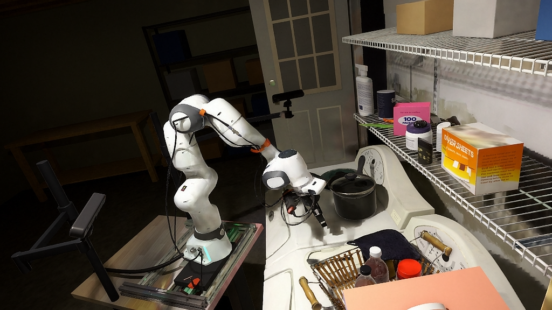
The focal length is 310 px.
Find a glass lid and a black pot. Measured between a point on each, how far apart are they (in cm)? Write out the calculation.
Glass lid: at (366, 184), depth ≈ 129.1 cm
Black pot: at (344, 209), depth ≈ 131.1 cm
Difference across the image ≈ 13.9 cm
Depth difference = 131.1 - 129.1 = 2.0 cm
Total distance = √(difference across the image² + depth difference²) = √(13.9² + 2.0²) = 14.0 cm
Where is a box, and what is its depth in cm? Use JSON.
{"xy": [474, 159], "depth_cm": 80.2}
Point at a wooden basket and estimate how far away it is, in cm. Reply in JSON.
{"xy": [308, 290], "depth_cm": 84.7}
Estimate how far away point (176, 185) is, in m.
1.664
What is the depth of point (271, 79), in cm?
274.8
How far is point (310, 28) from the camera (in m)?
2.541
